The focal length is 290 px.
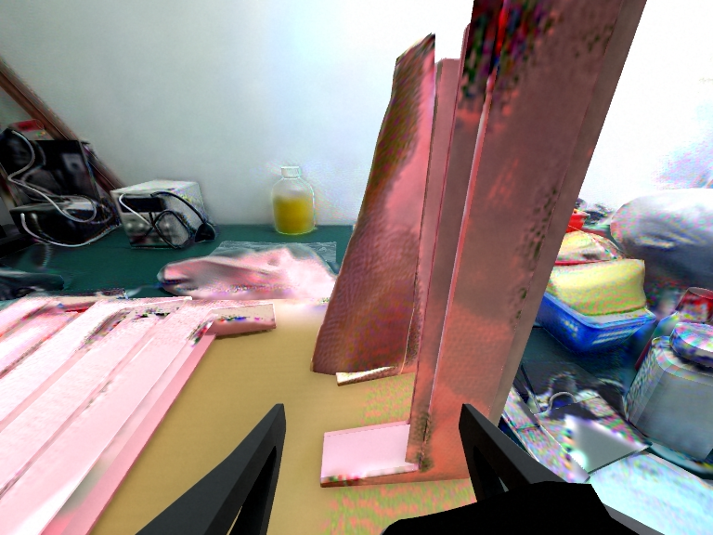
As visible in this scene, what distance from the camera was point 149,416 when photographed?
25.6 centimetres

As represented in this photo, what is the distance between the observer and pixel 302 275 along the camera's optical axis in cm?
57.2

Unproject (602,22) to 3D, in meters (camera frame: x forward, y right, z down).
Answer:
(0.095, 0.080, -0.080)

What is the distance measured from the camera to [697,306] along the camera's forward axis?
35.8cm

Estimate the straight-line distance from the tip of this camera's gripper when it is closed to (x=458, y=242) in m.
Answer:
0.083

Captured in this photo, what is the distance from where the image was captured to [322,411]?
0.875 ft

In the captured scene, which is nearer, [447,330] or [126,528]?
[447,330]

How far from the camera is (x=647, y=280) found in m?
0.565

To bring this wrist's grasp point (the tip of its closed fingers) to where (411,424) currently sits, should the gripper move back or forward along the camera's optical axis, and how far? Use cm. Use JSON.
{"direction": "forward", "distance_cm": 6.8}

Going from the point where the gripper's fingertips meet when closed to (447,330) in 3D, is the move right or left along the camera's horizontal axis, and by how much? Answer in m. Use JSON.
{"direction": "right", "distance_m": 0.040}

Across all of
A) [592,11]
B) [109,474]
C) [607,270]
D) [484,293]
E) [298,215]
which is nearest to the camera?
[592,11]

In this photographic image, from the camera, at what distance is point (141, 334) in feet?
0.988

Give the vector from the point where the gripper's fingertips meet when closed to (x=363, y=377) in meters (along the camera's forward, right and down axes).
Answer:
(0.172, 0.000, 0.050)

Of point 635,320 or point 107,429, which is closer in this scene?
point 107,429

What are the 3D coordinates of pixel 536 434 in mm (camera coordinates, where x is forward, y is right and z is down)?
(306, 190, 177)

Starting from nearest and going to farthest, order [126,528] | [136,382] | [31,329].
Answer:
[126,528] < [136,382] < [31,329]

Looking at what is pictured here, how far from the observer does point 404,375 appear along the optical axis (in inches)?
11.80

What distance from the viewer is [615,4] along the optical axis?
0.304ft

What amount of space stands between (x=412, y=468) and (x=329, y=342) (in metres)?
0.128

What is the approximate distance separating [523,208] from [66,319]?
0.448 metres

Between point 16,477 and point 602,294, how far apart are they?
0.685 metres

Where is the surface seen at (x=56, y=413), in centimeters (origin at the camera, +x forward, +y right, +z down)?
(21.8, -22.7, 11.1)

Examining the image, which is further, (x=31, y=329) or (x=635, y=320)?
(x=635, y=320)

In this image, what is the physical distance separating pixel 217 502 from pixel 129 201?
92.6 centimetres

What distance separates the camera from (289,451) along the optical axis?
23.4cm

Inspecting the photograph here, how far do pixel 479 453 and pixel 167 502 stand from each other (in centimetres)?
22.3

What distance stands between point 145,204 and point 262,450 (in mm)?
886
